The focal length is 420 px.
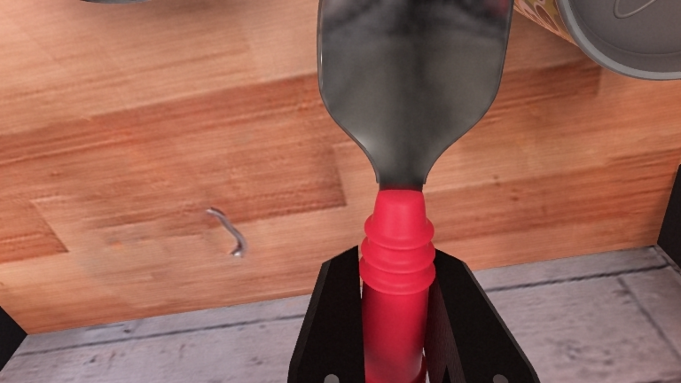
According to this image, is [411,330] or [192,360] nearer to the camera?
[411,330]

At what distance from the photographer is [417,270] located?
3.53 inches

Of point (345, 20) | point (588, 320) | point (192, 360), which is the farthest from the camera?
point (192, 360)

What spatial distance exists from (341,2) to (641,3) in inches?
2.95

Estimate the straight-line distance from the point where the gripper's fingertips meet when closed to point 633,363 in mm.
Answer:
123

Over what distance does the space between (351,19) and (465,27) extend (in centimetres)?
2.0

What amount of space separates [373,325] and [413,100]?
0.174 ft

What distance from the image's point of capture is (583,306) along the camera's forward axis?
18.9 centimetres

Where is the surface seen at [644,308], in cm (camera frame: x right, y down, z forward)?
(13.3, 5.1, 18.2)

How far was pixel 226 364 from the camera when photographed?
20.2 cm

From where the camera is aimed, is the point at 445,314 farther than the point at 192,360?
No

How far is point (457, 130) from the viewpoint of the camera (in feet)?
0.277

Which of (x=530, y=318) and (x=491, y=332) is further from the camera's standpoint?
(x=530, y=318)

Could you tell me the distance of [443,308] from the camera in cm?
8.9

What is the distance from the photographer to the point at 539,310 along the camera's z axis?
192mm

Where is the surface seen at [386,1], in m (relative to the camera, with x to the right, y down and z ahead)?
(0.008, -0.033, 0.073)

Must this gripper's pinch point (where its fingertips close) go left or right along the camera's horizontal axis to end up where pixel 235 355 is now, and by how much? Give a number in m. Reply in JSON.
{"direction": "left", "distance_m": 0.065}

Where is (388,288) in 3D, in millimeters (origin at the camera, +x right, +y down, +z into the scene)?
(11, 21, 91)

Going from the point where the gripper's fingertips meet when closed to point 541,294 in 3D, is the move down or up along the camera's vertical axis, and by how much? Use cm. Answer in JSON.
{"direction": "down", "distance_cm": 2.6}

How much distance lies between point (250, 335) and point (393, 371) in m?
0.126

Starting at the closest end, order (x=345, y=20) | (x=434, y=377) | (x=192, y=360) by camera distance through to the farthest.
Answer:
(x=345, y=20) < (x=434, y=377) < (x=192, y=360)

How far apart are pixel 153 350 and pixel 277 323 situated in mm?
67

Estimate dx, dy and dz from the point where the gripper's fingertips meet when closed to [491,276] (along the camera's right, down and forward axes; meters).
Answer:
(0.064, 0.020, 0.101)

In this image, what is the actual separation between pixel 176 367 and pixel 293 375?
0.161 metres

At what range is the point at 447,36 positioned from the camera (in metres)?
0.077

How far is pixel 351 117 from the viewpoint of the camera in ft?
0.279

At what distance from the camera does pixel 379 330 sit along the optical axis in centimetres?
9.9
